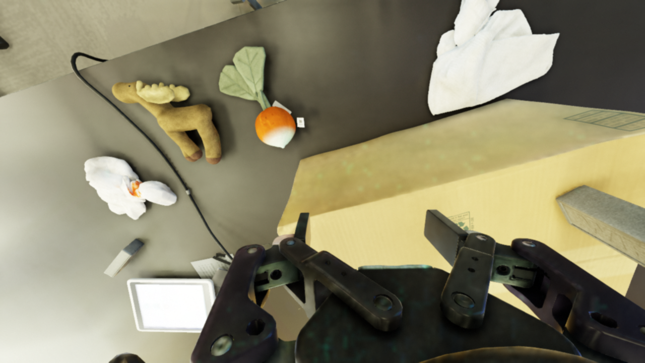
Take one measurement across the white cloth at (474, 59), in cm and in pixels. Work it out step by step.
Actual span ≈ 21.6 cm
Opposite edges: (436, 50), (541, 75)
Span in the image = √((541 − 436)² + (75 − 50)²) = 108 px
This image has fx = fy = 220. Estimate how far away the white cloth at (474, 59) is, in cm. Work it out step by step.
Depth = focal length × actual span ÷ span in the image = 220 × 21.6 ÷ 108 = 44.0 cm
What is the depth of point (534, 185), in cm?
25.7
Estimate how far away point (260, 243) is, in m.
0.639
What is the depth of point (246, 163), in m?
0.532
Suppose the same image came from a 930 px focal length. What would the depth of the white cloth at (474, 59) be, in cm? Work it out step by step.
Depth = focal length × actual span ÷ span in the image = 930 × 21.6 ÷ 108 = 186.0 cm
